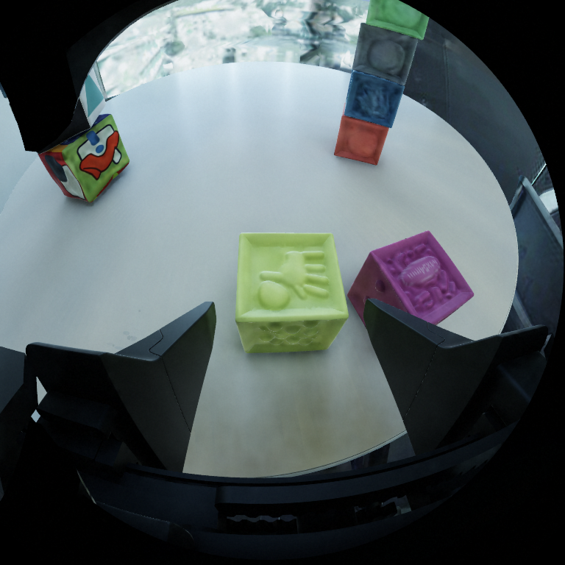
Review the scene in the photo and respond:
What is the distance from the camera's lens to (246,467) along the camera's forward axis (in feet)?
0.404

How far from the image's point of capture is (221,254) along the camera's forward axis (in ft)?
0.649

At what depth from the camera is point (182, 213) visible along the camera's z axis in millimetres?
220

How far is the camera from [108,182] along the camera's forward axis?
23.7 centimetres

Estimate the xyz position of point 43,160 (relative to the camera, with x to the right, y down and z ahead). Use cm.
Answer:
(-27.4, -14.1, 17.6)

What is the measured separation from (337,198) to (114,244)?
8.61 inches

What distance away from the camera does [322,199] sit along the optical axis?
0.770 feet

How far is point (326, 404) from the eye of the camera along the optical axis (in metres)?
0.145

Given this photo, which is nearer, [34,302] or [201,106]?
[34,302]

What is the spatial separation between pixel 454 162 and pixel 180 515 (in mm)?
462

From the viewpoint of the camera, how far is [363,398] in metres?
0.147

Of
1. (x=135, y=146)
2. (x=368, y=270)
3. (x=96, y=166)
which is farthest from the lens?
(x=135, y=146)

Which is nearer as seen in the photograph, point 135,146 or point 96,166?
point 96,166

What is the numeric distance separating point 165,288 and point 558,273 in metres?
0.880

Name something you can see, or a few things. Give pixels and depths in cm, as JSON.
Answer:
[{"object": "dark blue block", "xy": [381, 93], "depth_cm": 19.5}, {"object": "grey block", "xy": [384, 43], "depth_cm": 14.9}, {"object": "red orange block", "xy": [365, 138], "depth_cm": 24.8}, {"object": "yellow green block", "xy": [296, 298], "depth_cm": 12.5}]

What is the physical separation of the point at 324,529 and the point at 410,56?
0.302 metres

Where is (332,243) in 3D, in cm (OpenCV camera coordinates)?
(2.8, -2.1, 13.8)

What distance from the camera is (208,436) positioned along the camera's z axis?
131 millimetres
